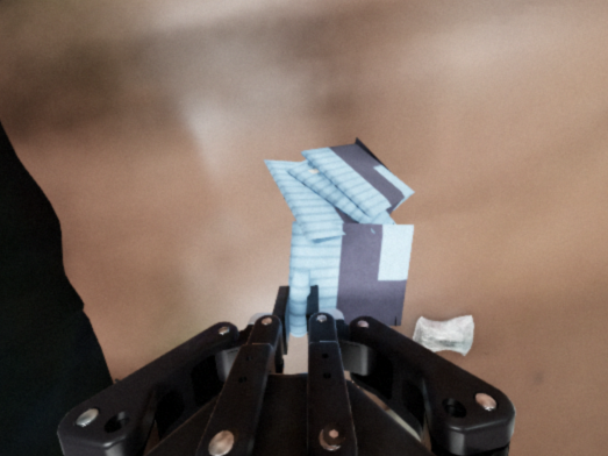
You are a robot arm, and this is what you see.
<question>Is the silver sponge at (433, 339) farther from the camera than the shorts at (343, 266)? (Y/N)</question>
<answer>Y</answer>
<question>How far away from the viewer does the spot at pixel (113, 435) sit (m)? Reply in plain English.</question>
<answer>The camera is separated from the spot at pixel (113, 435) by 0.067m.</answer>
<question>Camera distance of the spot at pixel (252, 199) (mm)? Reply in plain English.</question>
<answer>Looking through the camera, the spot at pixel (252, 199) is about 460mm away.</answer>
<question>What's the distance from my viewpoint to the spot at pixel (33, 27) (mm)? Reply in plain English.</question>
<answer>The camera sees the spot at pixel (33, 27) at a depth of 400mm.</answer>
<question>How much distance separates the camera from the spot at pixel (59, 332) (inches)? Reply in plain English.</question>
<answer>The spot at pixel (59, 332) lies at roughly 18.4in from the camera.</answer>
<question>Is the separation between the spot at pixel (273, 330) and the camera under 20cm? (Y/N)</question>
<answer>Y</answer>
